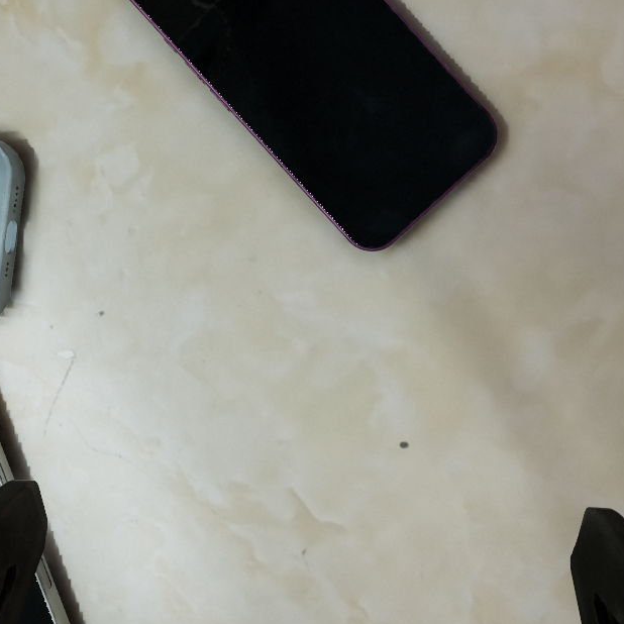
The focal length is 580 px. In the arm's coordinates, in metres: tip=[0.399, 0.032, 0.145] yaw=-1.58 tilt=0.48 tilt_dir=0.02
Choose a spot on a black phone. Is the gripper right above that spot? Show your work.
Black phone: pixel (350, 119)
Where the gripper would land: (327, 370)
Gap right in the image ≈ 0.004 m
Gap up in the image ≈ 0.097 m
Image right, in the arm's axes = (cos(yaw), sin(yaw)) = (cos(-1.58), sin(-1.58)) = (-0.009, -1.000)
Image up, in the arm's axes = (-sin(yaw), cos(yaw)) = (1.000, -0.009)
Move = gap right × image right + gap up × image up = 0.004 × (-0.009, -1.000) + 0.097 × (1.000, -0.009) = (0.097, -0.005) m
New position = tip + move = (0.399, 0.032) + (0.097, -0.005) = (0.496, 0.027) m
Length of the move = √(0.097² + (-0.005)²) = 0.097 m
Lined up (within 0.02 m)? 0.097 ≥ 0.02, so no
